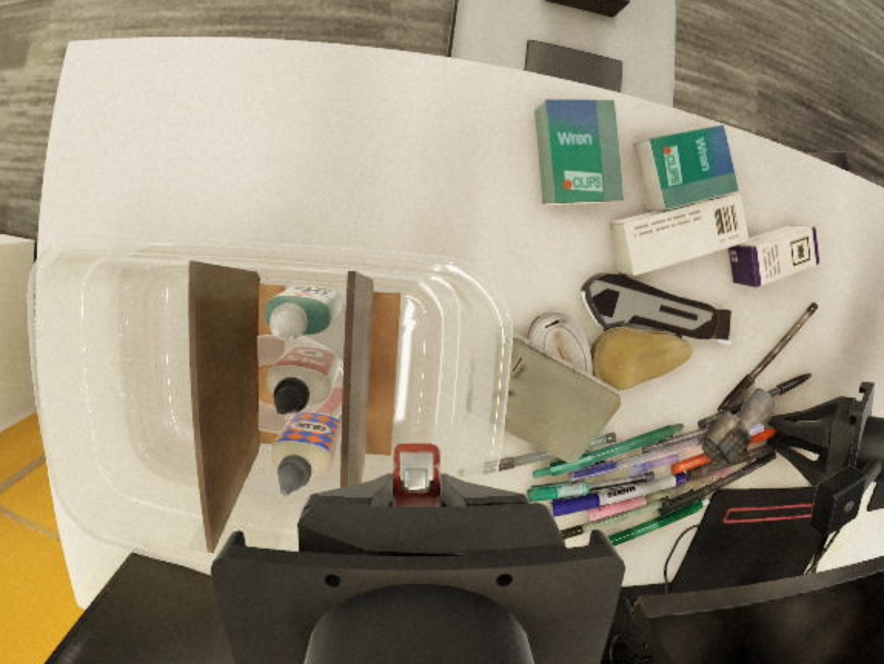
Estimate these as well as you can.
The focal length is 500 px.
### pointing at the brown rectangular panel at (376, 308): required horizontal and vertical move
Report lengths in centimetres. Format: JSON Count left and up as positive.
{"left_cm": 2.8, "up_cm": 5.7}

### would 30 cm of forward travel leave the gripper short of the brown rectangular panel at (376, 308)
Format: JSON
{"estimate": false}

